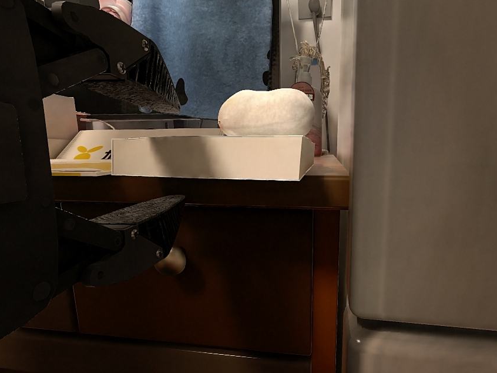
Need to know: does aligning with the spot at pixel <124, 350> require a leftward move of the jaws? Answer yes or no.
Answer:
Yes
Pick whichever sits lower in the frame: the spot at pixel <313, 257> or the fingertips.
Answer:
The spot at pixel <313, 257>
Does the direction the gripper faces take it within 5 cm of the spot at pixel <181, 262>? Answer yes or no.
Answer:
No
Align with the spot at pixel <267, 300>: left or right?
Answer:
right
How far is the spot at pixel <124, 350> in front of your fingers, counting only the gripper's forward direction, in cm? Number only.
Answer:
4.0
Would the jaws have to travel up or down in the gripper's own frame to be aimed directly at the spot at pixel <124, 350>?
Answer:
down
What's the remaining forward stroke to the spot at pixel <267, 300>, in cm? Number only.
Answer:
3.1
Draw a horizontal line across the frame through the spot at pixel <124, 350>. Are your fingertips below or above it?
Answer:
Above
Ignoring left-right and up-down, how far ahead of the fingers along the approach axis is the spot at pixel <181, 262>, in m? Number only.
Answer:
0.013
